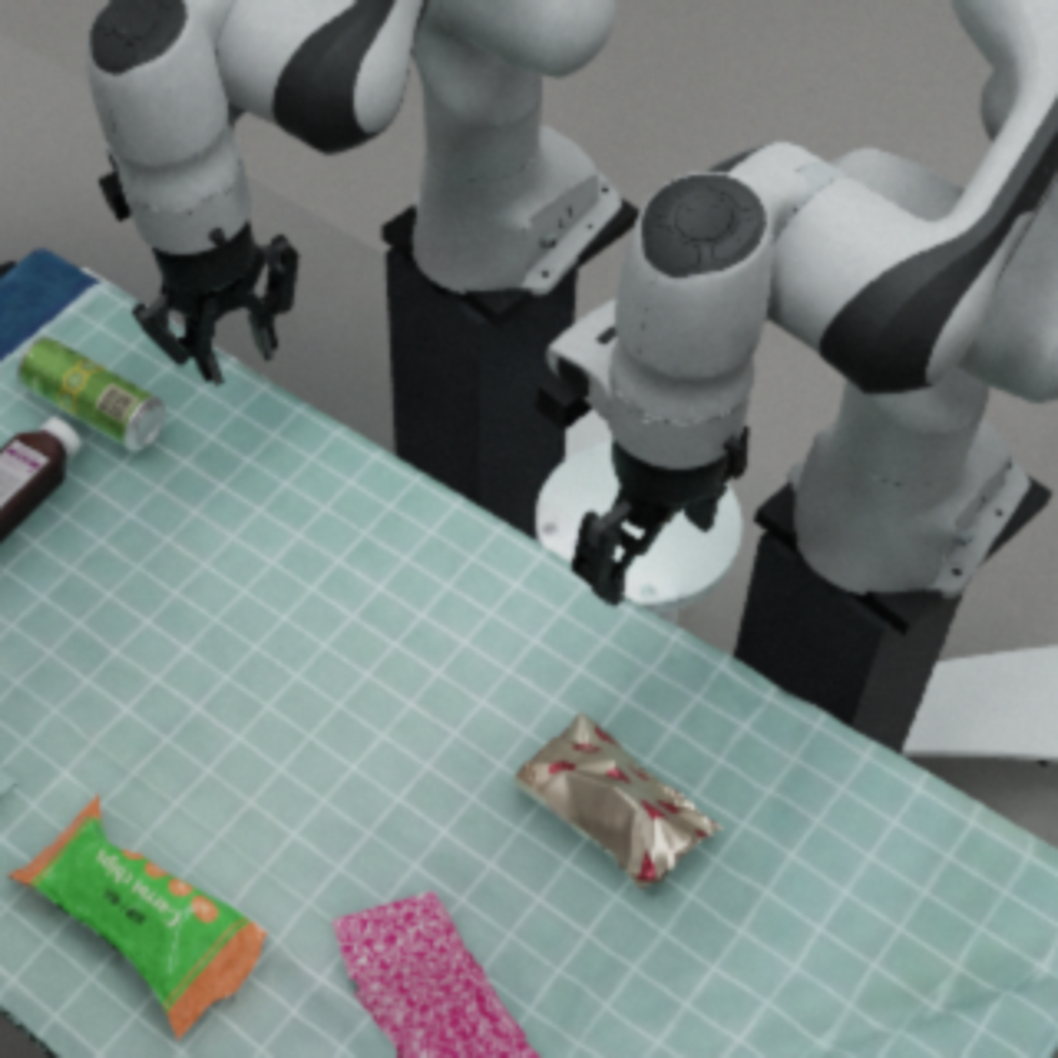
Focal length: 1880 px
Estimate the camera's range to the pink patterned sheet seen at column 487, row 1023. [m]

Roughly 1.44 m

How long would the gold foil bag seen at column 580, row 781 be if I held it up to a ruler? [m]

Roughly 0.14 m

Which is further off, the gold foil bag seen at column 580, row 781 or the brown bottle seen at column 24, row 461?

The brown bottle

